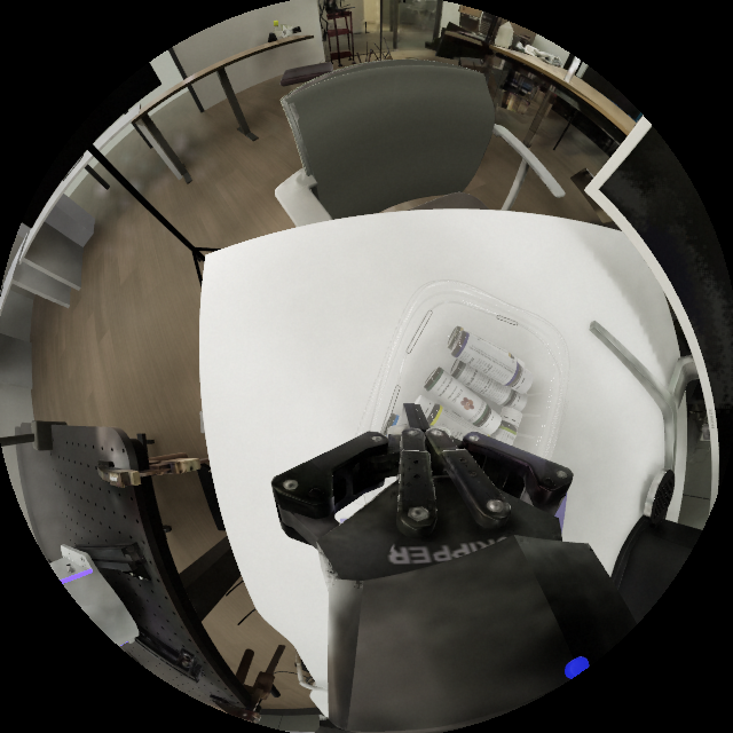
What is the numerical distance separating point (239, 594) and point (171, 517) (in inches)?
20.98

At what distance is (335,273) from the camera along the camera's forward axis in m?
0.257

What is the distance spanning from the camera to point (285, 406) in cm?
23.7

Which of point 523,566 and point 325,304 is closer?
point 523,566

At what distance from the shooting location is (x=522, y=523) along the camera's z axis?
0.204 feet

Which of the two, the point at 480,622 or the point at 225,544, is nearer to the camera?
the point at 480,622

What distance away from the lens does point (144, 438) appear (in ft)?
2.909

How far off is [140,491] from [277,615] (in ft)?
0.739

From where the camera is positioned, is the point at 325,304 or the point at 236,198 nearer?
the point at 325,304

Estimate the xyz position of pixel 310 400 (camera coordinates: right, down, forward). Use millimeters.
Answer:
(-52, 32, 237)

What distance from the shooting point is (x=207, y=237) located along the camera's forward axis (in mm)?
1120

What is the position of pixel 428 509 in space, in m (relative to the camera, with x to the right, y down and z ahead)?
(0.019, 0.043, 0.067)

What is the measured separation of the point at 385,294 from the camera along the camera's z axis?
0.824 feet

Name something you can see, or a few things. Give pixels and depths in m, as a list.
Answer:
- chair (378, 155): 0.408 m

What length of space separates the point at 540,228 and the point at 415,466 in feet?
1.190

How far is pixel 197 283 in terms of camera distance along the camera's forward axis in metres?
1.075

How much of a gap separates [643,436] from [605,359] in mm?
156

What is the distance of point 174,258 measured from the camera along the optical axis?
3.651ft
